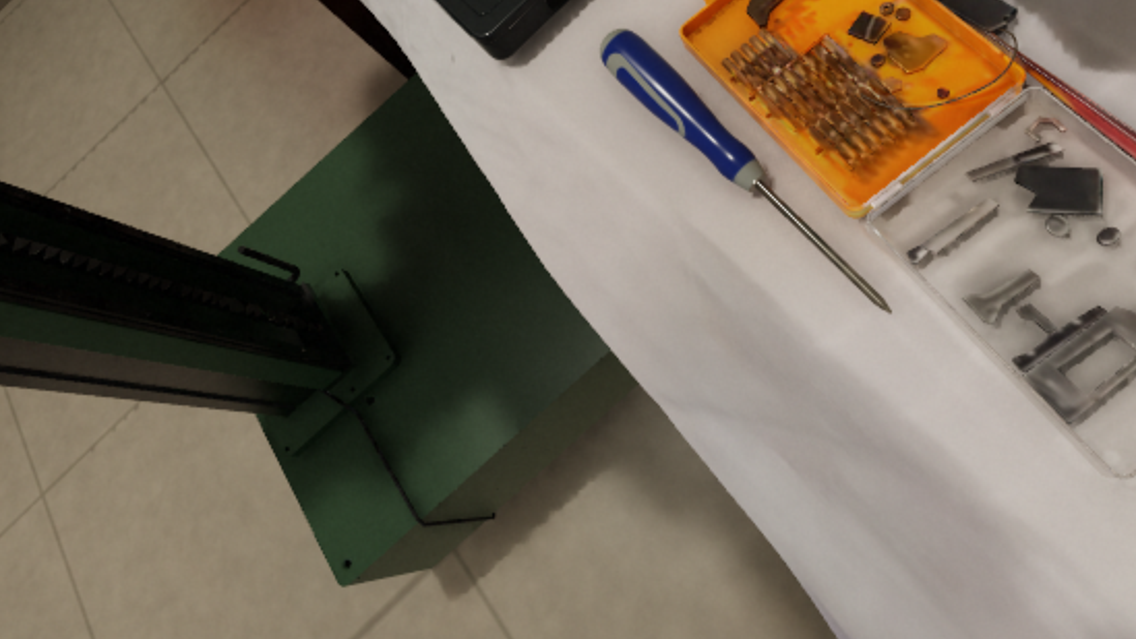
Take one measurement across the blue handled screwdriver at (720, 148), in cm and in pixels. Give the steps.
Actual span ≈ 16.9 cm
Edges: (606, 35), (877, 305)
Span in the image = √((877 − 606)² + (305 − 35)²) = 383 px
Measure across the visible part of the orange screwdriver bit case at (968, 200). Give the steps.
Actual span ≈ 9.1 cm
Edges: (901, 268), (1064, 105)
Span in the image = √((1064 − 901)² + (268 − 105)²) = 231 px
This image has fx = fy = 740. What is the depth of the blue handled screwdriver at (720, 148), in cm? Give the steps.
Depth = focal length × actual span / span in the image = 740 × 16.9 / 383 = 32.7 cm
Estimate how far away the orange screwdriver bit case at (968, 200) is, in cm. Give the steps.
Depth = focal length × actual span / span in the image = 740 × 9.1 / 231 = 29.2 cm
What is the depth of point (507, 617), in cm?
102.9
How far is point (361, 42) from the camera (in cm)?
146.4
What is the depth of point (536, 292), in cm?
90.2
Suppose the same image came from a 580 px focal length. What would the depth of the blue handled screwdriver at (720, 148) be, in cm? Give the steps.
Depth = focal length × actual span / span in the image = 580 × 16.9 / 383 = 25.6 cm
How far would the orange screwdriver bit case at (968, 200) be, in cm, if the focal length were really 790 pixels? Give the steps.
Depth = focal length × actual span / span in the image = 790 × 9.1 / 231 = 31.1 cm
